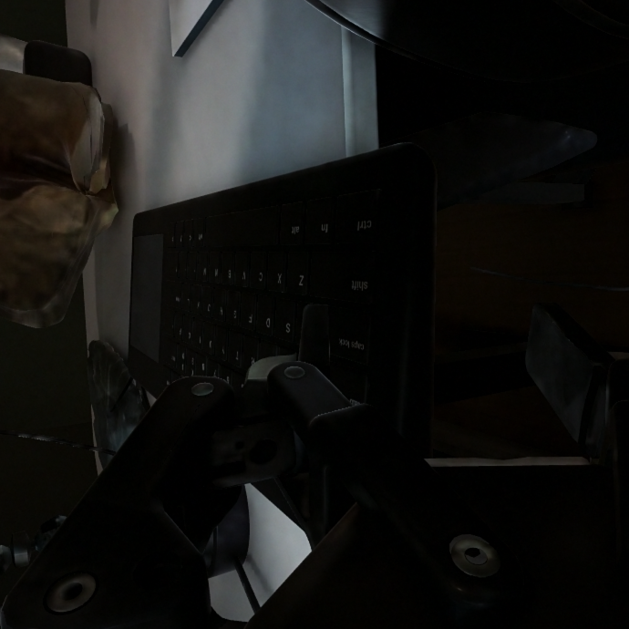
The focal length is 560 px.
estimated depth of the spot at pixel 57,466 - 44.8 in
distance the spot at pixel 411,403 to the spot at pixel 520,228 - 38.0 in
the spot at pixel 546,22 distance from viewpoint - 7.6 in
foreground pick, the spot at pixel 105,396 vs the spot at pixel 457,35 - The spot at pixel 457,35
